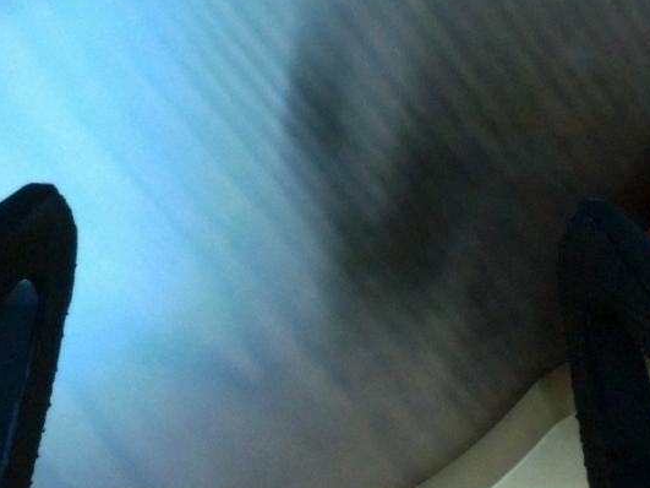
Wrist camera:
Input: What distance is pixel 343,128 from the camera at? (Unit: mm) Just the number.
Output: 136
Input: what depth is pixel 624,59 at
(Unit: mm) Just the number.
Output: 125
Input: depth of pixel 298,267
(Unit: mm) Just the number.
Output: 152
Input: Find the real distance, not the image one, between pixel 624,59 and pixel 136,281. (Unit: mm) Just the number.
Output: 126
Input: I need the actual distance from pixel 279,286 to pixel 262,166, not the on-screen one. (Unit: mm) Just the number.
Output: 32
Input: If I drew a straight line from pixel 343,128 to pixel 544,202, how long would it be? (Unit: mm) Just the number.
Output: 49
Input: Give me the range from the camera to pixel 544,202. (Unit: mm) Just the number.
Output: 139
